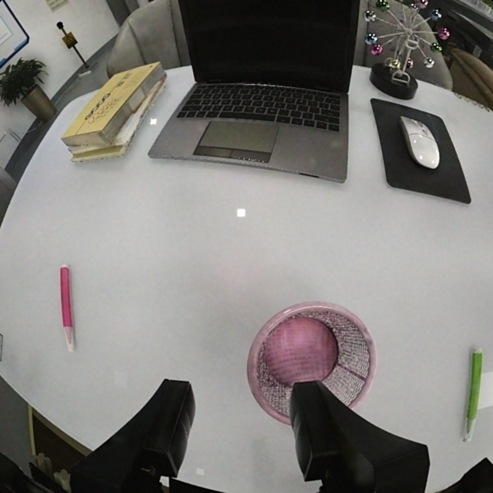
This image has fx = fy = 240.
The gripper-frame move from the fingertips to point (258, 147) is two centimetres right, eighteen centimetres up and twenty-three centimetres forward.
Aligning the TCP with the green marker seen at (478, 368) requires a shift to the right.
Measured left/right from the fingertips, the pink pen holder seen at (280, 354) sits four centimetres right.
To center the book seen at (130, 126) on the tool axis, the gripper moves twenty centimetres left and twenty-five centimetres up.
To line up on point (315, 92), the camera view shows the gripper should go up.
